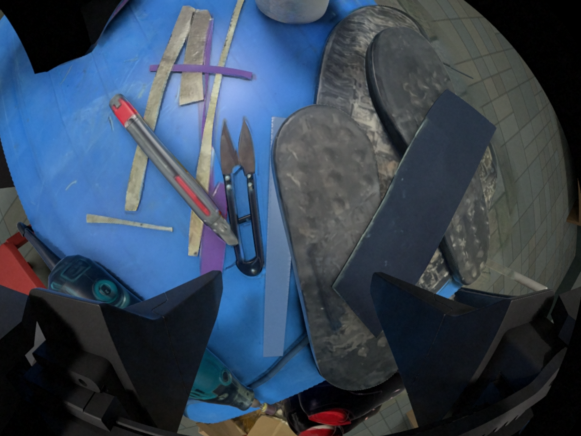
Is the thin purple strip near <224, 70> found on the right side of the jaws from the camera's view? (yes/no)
no
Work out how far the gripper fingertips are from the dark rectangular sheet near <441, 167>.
15.4 centimeters
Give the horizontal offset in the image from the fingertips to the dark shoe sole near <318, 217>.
right: 1.7 centimeters
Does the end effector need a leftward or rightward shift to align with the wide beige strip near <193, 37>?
left
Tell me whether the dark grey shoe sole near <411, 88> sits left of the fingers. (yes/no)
no
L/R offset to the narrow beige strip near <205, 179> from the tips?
left: 6.3 centimeters
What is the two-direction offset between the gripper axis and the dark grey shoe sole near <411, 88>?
right: 9.5 centimeters, then up: 11.9 centimeters
